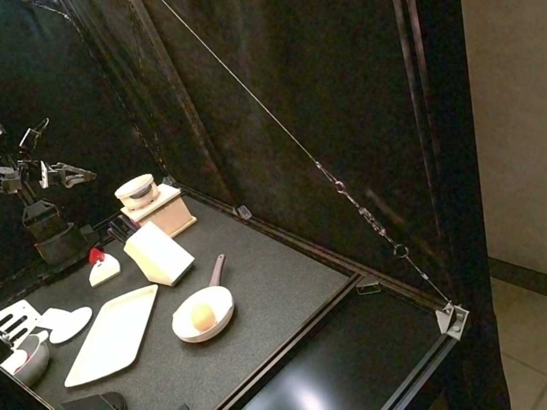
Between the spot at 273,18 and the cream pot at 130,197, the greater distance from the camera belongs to the cream pot at 130,197.
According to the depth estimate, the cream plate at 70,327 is 0.805 m from the camera.
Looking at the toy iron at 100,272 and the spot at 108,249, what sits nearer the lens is the toy iron at 100,272.
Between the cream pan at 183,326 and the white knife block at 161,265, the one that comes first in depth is the cream pan.
